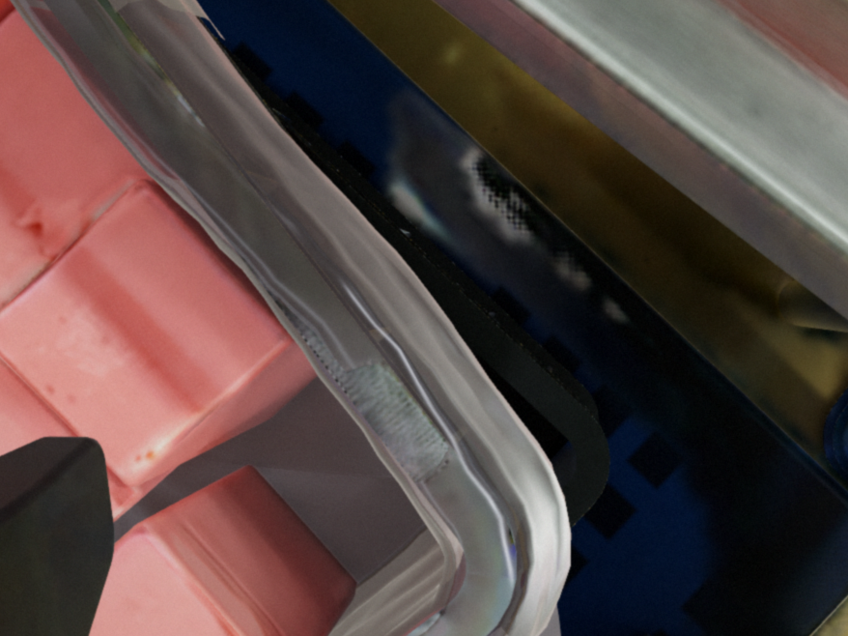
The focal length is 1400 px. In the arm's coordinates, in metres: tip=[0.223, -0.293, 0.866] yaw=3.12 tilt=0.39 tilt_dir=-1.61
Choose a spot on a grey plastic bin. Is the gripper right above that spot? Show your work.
Grey plastic bin: at (386, 418)
Where the gripper would land: (575, 319)
Gap right in the picture ~ -0.070 m
Gap up in the picture ~ -0.028 m
Picture right, in the arm's axes = (cos(yaw), sin(yaw)) = (cos(3.12), sin(3.12)) = (-1.000, 0.022)
Picture up, in the arm's axes = (-sin(yaw), cos(yaw)) = (-0.022, -1.000)
Move = gap right * picture right + gap up * picture up = -0.070 * (-1.000, 0.022) + (-0.028) * (-0.022, -1.000) = (0.071, 0.026) m
Goal = tip + move = (0.223, -0.293) + (0.071, 0.026) = (0.294, -0.267) m
Distance to move = sqrt(0.071**2 + 0.026**2) = 0.076 m
Lined up (within 0.02 m)? 0.076 >= 0.02, so no
